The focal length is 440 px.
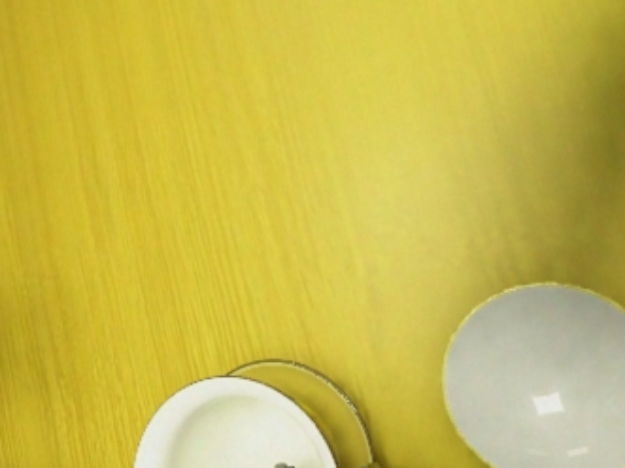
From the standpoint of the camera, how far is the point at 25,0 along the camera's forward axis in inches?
13.14

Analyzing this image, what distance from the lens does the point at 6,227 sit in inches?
12.06

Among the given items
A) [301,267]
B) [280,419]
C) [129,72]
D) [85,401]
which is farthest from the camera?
[129,72]

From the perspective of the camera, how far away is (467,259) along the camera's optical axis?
201 millimetres

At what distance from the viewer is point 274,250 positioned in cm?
23.5

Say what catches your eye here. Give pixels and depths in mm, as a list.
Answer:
- teacup lid (578, 363): 161 mm

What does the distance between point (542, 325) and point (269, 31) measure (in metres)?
0.205

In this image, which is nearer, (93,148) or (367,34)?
(367,34)

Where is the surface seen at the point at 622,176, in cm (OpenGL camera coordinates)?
(13.0, 2.2, -18.6)

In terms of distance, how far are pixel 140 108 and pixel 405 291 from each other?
19.3cm

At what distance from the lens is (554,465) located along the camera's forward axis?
15.0cm

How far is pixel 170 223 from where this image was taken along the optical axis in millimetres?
261

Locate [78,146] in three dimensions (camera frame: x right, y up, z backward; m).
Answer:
(-0.146, 0.051, -0.296)

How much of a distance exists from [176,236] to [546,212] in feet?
0.628

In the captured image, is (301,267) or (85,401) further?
(85,401)

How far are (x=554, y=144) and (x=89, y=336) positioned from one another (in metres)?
0.271

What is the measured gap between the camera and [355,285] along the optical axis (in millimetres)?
216

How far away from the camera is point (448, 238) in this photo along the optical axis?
20.6cm
